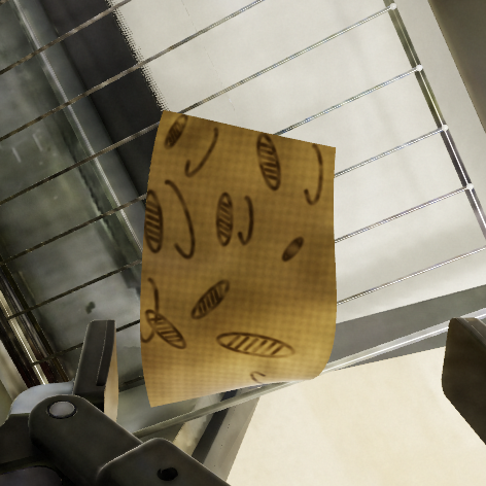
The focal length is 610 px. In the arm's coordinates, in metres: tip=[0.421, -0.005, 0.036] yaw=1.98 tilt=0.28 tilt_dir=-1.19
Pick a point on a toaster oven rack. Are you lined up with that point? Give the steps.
Toaster oven rack: pixel (419, 75)
Going straight down, the gripper lands at: (284, 285)
Offset right in the image ≈ 0.041 m
Offset up in the image ≈ 0.066 m
Image right, in the arm's axes = (cos(yaw), sin(yaw)) = (cos(1.98), sin(1.98)) = (-0.398, 0.917)
Image up, in the arm's axes = (-sin(yaw), cos(yaw)) = (-0.917, -0.398)
Move = offset right · image right + offset up · image up = 0.041 · (-0.398, 0.917) + 0.066 · (-0.917, -0.398) = (-0.077, 0.011) m
Goal = tip + move = (0.421, -0.005) + (-0.077, 0.011) = (0.344, 0.006) m
Distance to move = √((-0.077)² + 0.011²) = 0.078 m
Lined up (within 0.02 m)? 0.078 ≥ 0.02, so no
